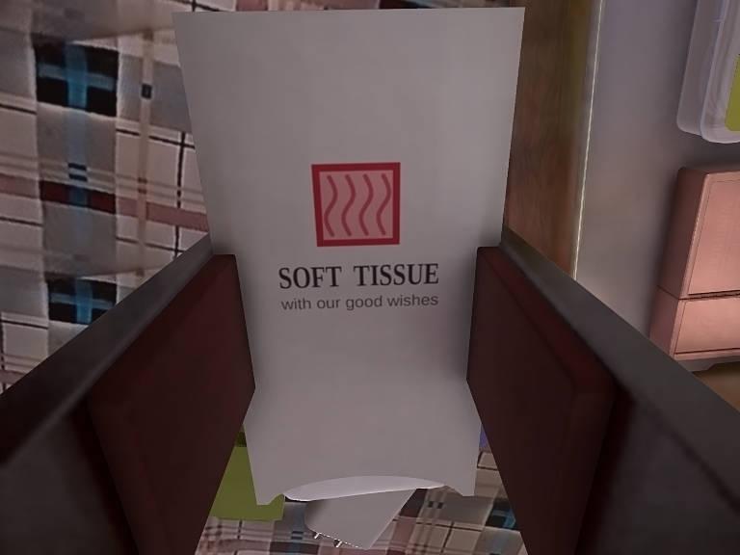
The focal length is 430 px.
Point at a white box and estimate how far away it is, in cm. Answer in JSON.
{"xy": [359, 335], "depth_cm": 6.6}
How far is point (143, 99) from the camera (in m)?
0.15
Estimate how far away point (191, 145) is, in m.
0.16
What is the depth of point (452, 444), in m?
0.08
